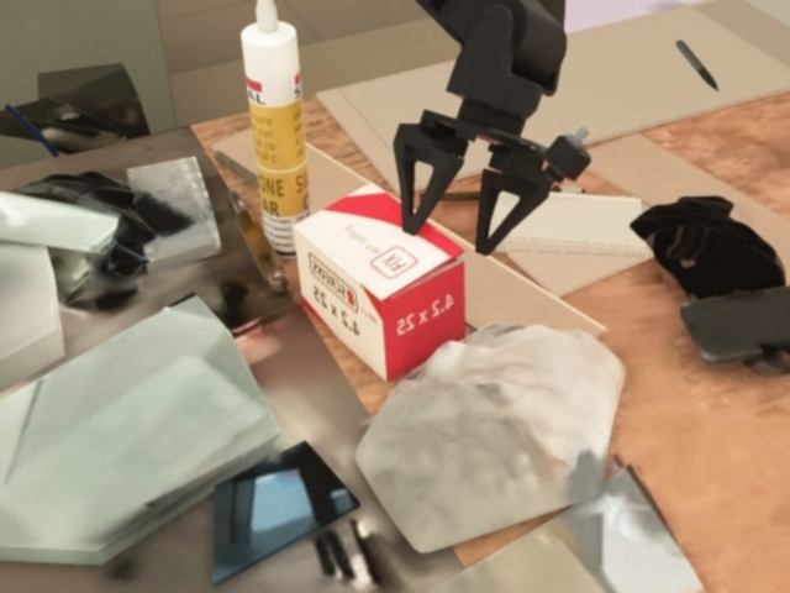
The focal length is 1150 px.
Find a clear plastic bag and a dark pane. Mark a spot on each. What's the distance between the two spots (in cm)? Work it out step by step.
Clear plastic bag: pixel (462, 428), depth ≈ 86.5 cm
Dark pane: pixel (268, 507), depth ≈ 84.0 cm
Offset across the image ≈ 15.4 cm
Depth offset = 86.5 − 84.0 = 2.5 cm
Total distance = √(offset across the image² + depth offset²) = √(15.4² + 2.5²) = 15.6 cm
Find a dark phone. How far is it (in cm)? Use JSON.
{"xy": [764, 323], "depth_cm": 95.0}
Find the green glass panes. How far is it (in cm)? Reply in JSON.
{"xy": [162, 416], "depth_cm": 90.3}
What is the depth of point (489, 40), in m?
0.937
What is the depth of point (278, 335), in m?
1.003
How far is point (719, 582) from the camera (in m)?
0.782
